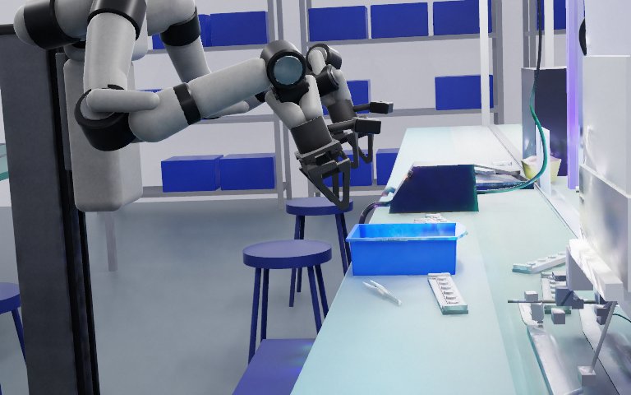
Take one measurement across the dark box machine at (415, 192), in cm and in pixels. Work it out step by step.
Real size ≈ 12.3 cm
Edges: (413, 163), (418, 213)
Size in the image = √((418 - 413)² + (213 - 163)²) = 50 px
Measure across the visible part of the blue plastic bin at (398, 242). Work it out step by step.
Real size ≈ 18.9 cm
Edges: (350, 250), (456, 248)
Size in the image = √((456 - 350)² + (250 - 248)²) = 106 px
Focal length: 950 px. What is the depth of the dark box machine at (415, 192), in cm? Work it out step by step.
Depth = focal length × real size / size in the image = 950 × 12.3 / 50 = 233.7 cm
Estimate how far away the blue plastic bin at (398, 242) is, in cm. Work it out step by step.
Depth = focal length × real size / size in the image = 950 × 18.9 / 106 = 169.4 cm
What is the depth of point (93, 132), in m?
1.430
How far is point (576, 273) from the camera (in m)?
1.144
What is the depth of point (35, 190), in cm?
181.4
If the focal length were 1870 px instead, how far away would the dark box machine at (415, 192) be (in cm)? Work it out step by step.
Depth = focal length × real size / size in the image = 1870 × 12.3 / 50 = 460.0 cm
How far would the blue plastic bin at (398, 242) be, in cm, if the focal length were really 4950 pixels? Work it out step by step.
Depth = focal length × real size / size in the image = 4950 × 18.9 / 106 = 882.6 cm
